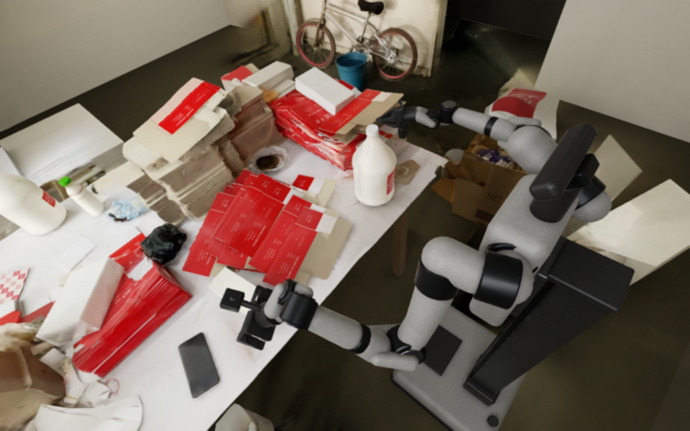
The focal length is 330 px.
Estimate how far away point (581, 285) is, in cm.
63.4
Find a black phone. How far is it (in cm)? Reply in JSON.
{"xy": [198, 347], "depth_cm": 96.3}
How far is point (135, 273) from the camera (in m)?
1.133
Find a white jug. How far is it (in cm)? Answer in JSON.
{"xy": [44, 210], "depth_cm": 128.8}
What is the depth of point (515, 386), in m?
1.434
